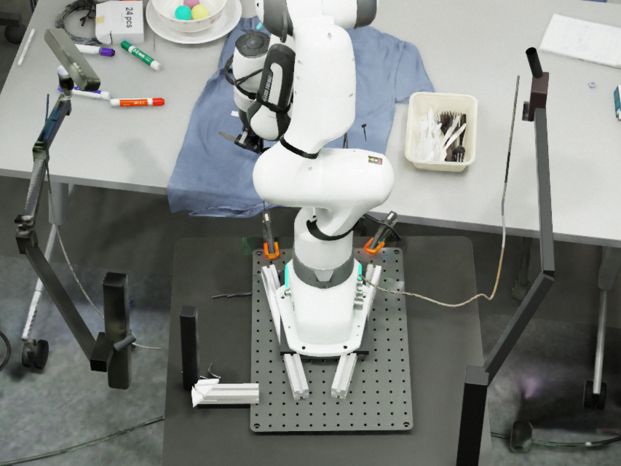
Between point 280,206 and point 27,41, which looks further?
point 27,41

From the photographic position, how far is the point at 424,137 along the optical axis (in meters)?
3.870

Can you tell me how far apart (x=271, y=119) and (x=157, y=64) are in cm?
70.5

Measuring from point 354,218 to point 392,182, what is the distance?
0.099 meters

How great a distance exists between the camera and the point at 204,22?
4042 millimetres

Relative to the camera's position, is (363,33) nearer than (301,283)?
No

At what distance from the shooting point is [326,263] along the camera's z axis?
10.809ft

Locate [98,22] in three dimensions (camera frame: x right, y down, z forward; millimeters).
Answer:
(-496, -491, 4095)

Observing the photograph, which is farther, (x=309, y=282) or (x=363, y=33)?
(x=363, y=33)

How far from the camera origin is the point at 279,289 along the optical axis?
3446 mm

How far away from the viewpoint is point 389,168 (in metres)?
3.171

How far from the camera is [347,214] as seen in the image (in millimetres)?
3191

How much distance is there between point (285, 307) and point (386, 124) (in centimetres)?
66.2

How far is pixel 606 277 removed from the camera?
4287 millimetres

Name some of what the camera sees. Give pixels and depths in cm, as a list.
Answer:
- beige tray (466, 103): 390.1 cm
- white box (114, 20): 409.5 cm

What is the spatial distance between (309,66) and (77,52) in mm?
551

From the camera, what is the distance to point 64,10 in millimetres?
4151

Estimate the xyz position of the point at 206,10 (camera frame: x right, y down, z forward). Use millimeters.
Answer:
(-244, -521, 4100)
